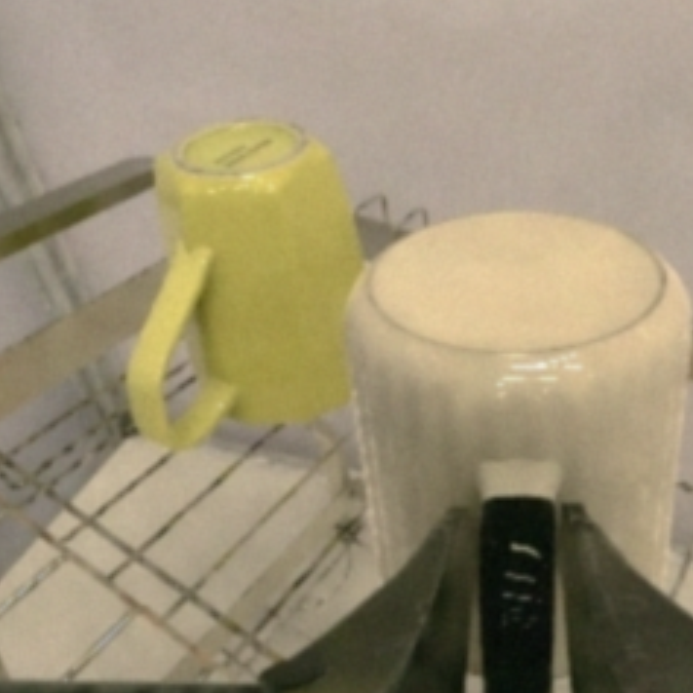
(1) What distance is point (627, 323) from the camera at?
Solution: 13.8 cm
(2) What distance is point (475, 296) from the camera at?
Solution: 15.7 cm
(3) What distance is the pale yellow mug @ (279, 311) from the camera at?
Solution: 28.0 cm
